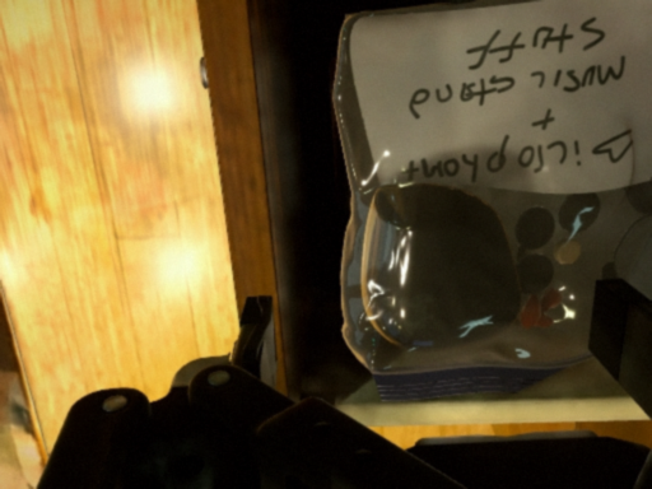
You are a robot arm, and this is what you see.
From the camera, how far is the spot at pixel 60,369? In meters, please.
1.364 meters.

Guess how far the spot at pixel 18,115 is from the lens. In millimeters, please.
1154 millimeters.

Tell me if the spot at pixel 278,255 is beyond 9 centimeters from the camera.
Yep.

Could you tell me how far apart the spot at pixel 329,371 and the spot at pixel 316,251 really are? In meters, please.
0.088 meters.

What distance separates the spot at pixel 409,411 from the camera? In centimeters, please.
25.7 centimeters.

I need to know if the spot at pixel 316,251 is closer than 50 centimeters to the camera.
Yep.

